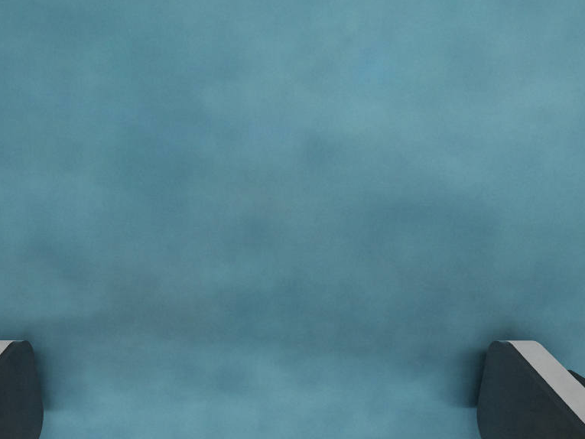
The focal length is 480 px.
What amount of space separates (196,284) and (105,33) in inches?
1.79

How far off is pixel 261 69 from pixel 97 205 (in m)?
0.037

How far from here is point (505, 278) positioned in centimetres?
9.3

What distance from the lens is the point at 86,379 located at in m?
0.093

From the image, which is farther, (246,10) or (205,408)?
(205,408)

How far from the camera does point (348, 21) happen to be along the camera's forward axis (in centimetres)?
7.7

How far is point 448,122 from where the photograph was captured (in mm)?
83

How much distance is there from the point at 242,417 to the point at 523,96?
0.079 metres

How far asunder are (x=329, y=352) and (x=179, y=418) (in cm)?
3.4

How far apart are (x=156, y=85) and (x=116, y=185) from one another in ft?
0.061

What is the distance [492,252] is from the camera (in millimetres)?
91

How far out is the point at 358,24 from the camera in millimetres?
77

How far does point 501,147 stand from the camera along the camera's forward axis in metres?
0.085

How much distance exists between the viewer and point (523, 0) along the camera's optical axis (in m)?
0.078

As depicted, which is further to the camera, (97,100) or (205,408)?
(205,408)

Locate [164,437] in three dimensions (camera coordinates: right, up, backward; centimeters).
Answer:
(-2.7, -4.6, -9.9)

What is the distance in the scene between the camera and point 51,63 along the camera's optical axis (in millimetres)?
75

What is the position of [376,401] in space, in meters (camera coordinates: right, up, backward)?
(0.017, -0.037, -0.100)

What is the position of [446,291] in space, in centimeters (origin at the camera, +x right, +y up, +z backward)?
(2.9, -1.4, -9.3)
